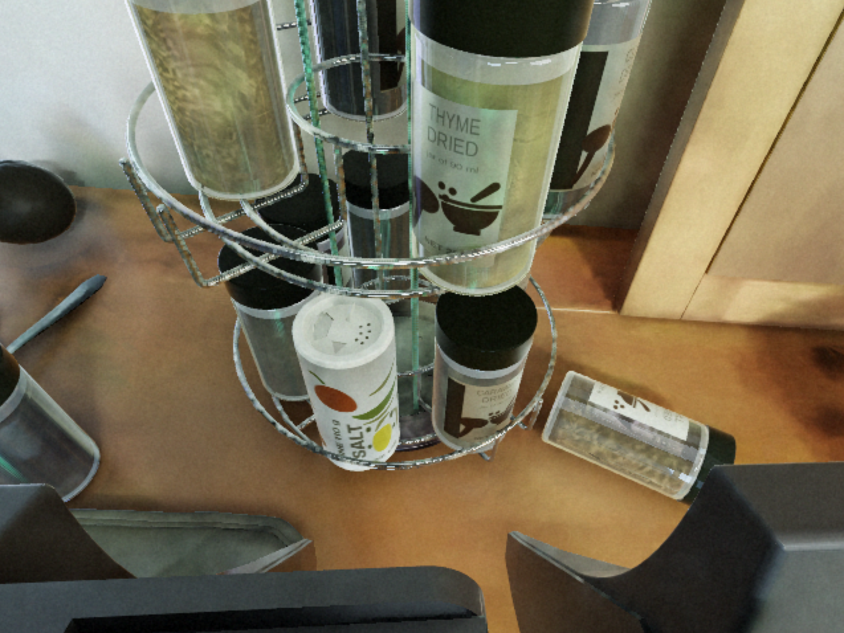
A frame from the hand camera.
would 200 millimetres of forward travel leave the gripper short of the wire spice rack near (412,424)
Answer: no
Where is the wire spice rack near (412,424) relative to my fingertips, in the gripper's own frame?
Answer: left 3 millimetres / down 59 millimetres / forward 132 millimetres
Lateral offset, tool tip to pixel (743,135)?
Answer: right 177 millimetres
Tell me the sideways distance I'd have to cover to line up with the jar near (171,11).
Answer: left 62 millimetres
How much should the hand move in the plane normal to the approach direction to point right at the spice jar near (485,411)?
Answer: right 33 millimetres / down 19 millimetres
